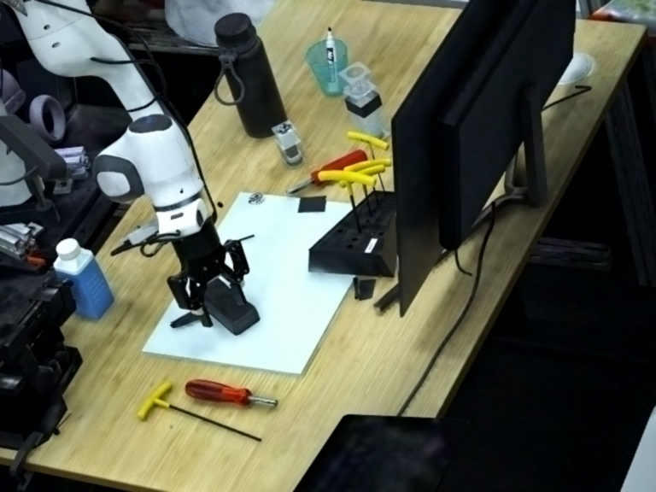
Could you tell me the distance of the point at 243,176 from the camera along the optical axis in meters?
4.119

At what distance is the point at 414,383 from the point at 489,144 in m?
0.392

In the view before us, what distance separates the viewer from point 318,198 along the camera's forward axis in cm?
402.0

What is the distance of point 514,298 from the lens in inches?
183.01

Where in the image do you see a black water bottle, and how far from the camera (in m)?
(254, 113), 4.146 m

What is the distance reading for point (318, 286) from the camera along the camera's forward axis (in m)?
3.847

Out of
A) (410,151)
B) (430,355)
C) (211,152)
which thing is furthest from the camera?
(211,152)

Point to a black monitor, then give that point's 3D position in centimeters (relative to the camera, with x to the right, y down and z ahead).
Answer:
(497, 96), at (26.4, -23.3, 359.9)

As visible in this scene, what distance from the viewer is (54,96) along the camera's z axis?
4.468 metres

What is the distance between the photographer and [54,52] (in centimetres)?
363.2

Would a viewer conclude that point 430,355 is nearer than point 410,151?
No

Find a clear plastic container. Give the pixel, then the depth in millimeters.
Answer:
(365, 98), 4025 millimeters

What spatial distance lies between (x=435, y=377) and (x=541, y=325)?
1108 millimetres

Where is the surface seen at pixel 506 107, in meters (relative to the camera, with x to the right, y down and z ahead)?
(0.283, -0.220, 3.663)

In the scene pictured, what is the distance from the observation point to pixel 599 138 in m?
5.066

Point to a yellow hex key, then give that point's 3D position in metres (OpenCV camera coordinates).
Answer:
(159, 393), at (-0.272, 0.238, 3.738)

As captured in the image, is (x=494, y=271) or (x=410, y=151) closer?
(x=410, y=151)

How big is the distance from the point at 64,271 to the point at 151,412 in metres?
0.308

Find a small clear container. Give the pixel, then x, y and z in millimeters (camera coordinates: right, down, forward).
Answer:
(289, 158), at (-67, -155, 4085)

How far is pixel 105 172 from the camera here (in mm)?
3693

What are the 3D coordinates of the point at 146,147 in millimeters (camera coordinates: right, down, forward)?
(-285, -155, 3635)

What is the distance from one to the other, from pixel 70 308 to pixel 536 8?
0.920 meters

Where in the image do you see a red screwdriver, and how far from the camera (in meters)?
[236, 395], 3.670 meters
